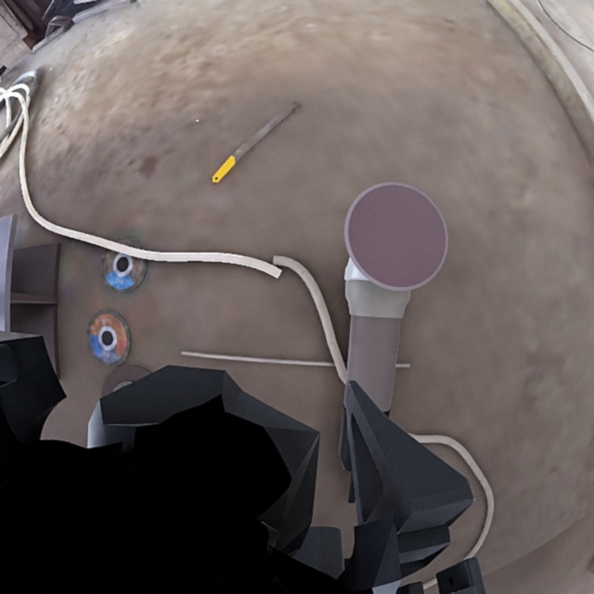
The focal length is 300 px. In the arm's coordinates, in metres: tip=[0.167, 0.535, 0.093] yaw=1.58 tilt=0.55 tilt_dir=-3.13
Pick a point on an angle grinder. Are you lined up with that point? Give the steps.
Angle grinder: at (379, 283)
Where the gripper would land: (290, 341)
Offset right in the image: about 0.072 m
Offset up in the image: about 0.056 m
Image right, in the arm's axes = (cos(yaw), sin(yaw)) = (cos(1.58), sin(1.58)) = (-0.009, 1.000)
Image up, in the arm's axes = (-sin(yaw), cos(yaw)) = (-1.000, -0.009)
Move = offset right * image right + offset up * image up = 0.072 * (-0.009, 1.000) + 0.056 * (-1.000, -0.009) = (-0.057, 0.071) m
New position = tip + move = (0.167, 0.535) + (-0.057, 0.071) = (0.110, 0.606) m
Distance to move = sqrt((-0.057)^2 + 0.071^2) = 0.091 m
Lined up (within 0.02 m)? 0.091 >= 0.02, so no
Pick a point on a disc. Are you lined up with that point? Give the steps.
Disc: at (111, 353)
Where the gripper would land: (290, 341)
Offset right in the image: about -0.222 m
Offset up in the image: about -0.021 m
Image right, in the arm's axes = (cos(yaw), sin(yaw)) = (cos(1.58), sin(1.58)) = (-0.009, 1.000)
Image up, in the arm's axes = (-sin(yaw), cos(yaw)) = (-1.000, -0.009)
Move = offset right * image right + offset up * image up = -0.222 * (-0.009, 1.000) + (-0.021) * (-1.000, -0.009) = (0.023, -0.222) m
New position = tip + move = (0.167, 0.535) + (0.023, -0.222) = (0.190, 0.313) m
Distance to move = sqrt(0.023^2 + (-0.222)^2) = 0.223 m
Lined up (within 0.02 m)? 0.223 >= 0.02, so no
